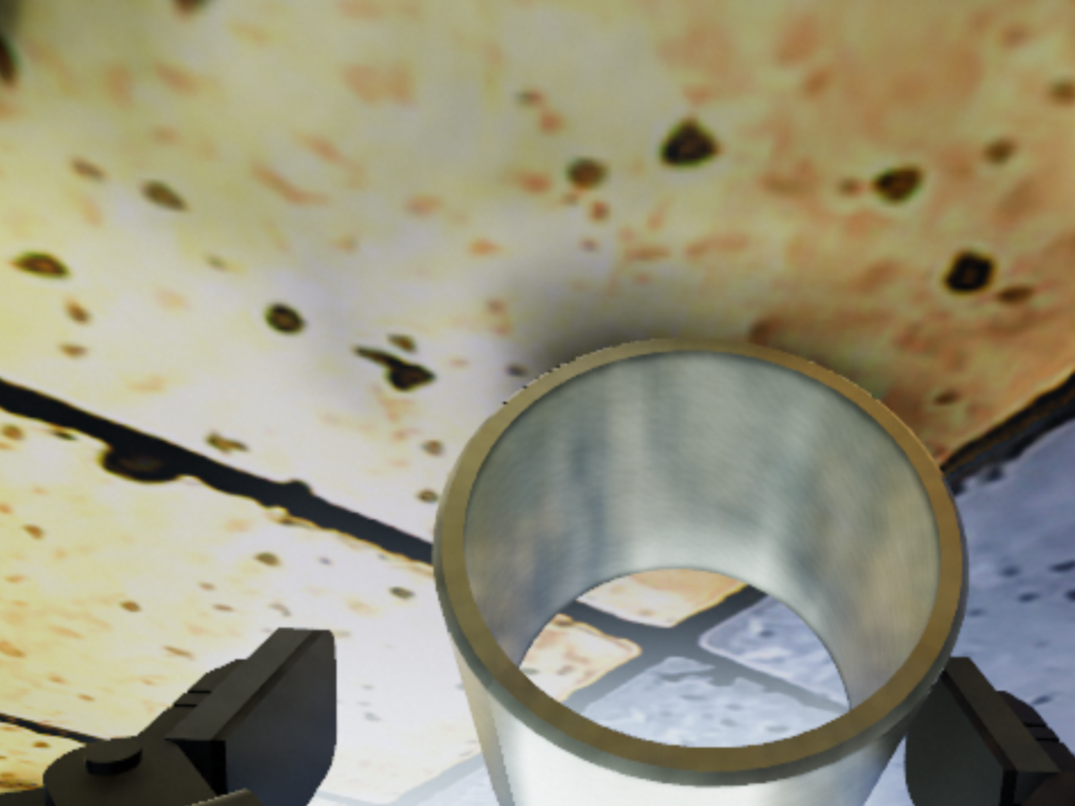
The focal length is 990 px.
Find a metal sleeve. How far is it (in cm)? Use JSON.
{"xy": [579, 488], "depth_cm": 16.3}
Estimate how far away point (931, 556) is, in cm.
13.1
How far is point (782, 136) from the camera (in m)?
0.121
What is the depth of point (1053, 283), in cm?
13.8
